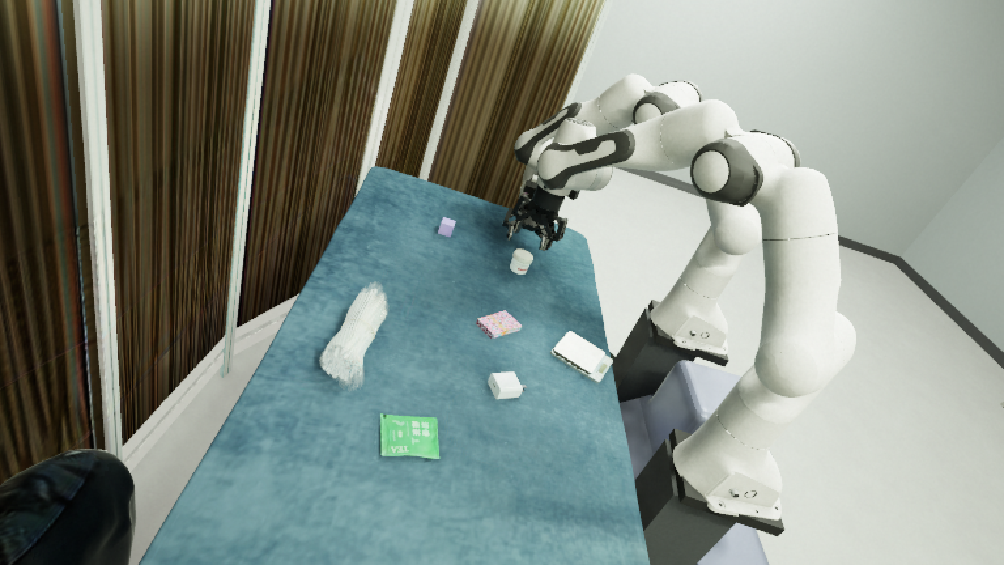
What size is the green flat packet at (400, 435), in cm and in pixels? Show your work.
True span ~ 9.6 cm
Opposite edges: (381, 434), (437, 437)
Span in pixels = sqrt((437 - 381)**2 + (437 - 434)**2) = 56 px
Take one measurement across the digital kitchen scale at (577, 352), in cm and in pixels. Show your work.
True span ~ 12.7 cm
Opposite edges: (559, 341), (606, 371)
Span in pixels = sqrt((606 - 559)**2 + (371 - 341)**2) = 56 px
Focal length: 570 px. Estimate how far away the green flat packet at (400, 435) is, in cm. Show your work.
Distance from the camera = focal length * true span / span in pixels = 570 * 9.6 / 56 = 97.7 cm
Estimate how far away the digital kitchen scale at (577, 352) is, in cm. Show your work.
Distance from the camera = focal length * true span / span in pixels = 570 * 12.7 / 56 = 129.3 cm
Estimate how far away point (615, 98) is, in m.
1.40
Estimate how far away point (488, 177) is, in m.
2.45
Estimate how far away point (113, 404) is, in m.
1.23
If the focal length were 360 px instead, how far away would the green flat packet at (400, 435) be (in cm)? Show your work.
Distance from the camera = focal length * true span / span in pixels = 360 * 9.6 / 56 = 61.7 cm
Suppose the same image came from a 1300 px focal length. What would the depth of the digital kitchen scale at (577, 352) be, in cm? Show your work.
Distance from the camera = focal length * true span / span in pixels = 1300 * 12.7 / 56 = 294.8 cm
